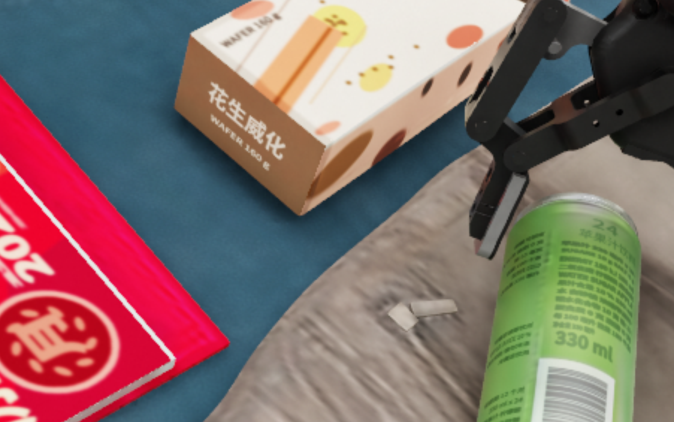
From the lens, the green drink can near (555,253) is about 47.8 cm away.
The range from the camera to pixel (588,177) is 59.9 cm.
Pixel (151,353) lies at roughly 44.3 cm from the camera.
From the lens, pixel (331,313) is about 49.2 cm away.
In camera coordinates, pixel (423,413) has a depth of 47.0 cm.
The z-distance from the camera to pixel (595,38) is 43.8 cm.
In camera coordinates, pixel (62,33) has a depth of 56.9 cm.
